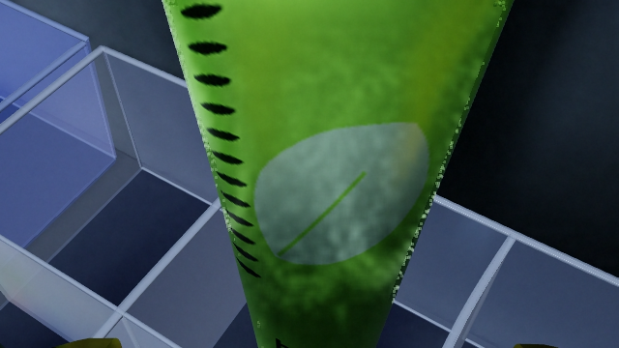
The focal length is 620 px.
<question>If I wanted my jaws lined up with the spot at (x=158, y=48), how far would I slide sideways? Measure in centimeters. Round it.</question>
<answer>For the spot at (x=158, y=48): 4 cm to the left.</answer>
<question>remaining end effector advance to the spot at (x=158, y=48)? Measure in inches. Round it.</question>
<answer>It's 4 in.</answer>
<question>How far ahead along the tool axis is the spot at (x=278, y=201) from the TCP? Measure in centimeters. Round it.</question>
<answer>1 cm in the pointing direction.</answer>
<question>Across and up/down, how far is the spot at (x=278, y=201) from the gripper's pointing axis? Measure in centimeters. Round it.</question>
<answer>The sideways and vertical offset from the gripper's axis to the spot at (x=278, y=201) is 1 cm to the left and 2 cm up.</answer>
